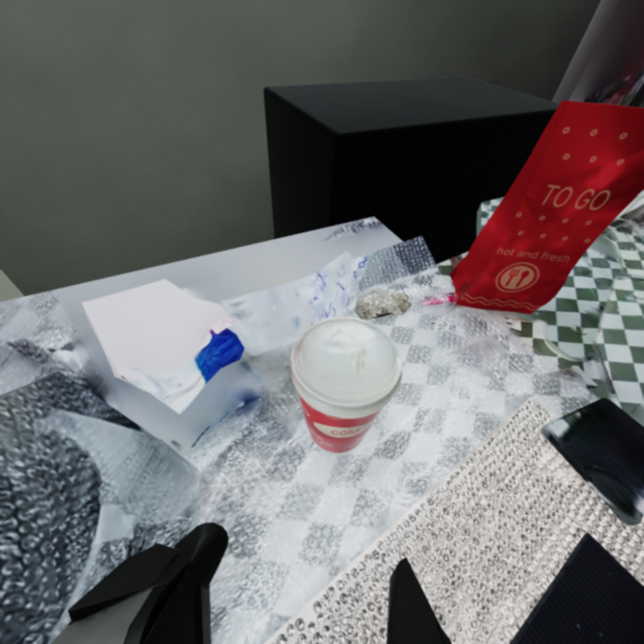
Camera-to-red paper carrier bag near (x=598, y=142) range?

Approximately 30.3 cm.

When you look at this photo, can you tell me which of the two, point (x=118, y=181) or the black phone near (x=592, y=434), is positioned farther away from the camera that took it?

Point (x=118, y=181).

I need to know if point (x=54, y=574) is closer than 15 cm to the camera. (Y/N)

N.

how far away is the black phone near (x=592, y=434) from point (x=203, y=22)

Approximately 144.7 cm.

For this image, determine the depth of point (x=166, y=580).

Approximately 6.4 cm.

Depth estimate for point (x=203, y=22), please.

Approximately 100.9 cm.

